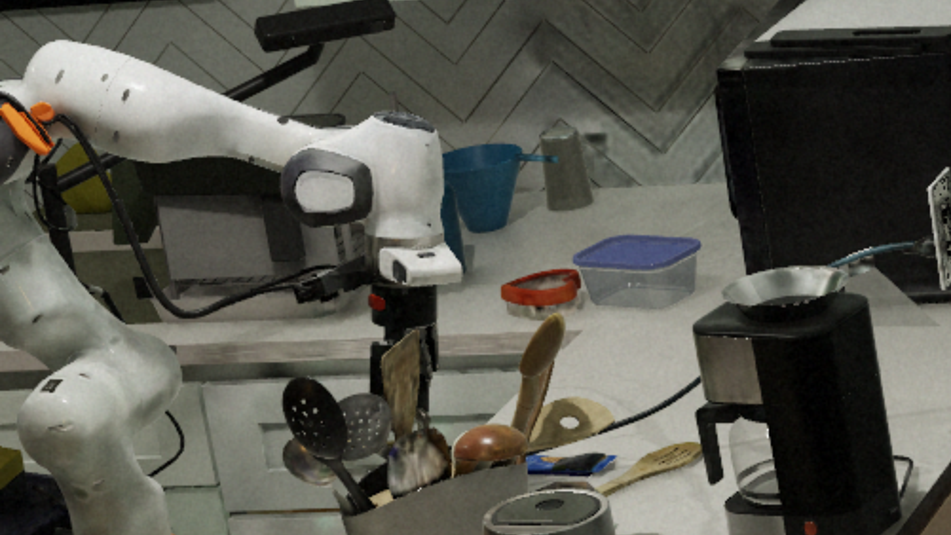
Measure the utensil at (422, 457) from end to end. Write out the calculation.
Real size ≈ 6.9 cm
Opposite edges: (387, 472), (447, 448)
Apparent size = sqrt((447 - 387)^2 + (472 - 448)^2) = 65 px
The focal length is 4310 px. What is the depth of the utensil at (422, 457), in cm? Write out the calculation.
Distance = focal length * real size / apparent size = 4310 * 6.9 / 65 = 457.5 cm
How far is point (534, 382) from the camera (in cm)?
453.8
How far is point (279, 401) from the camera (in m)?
5.728
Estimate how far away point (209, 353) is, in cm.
572.8
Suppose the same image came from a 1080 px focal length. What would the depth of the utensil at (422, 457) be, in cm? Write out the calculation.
Distance = focal length * real size / apparent size = 1080 * 6.9 / 65 = 114.6 cm
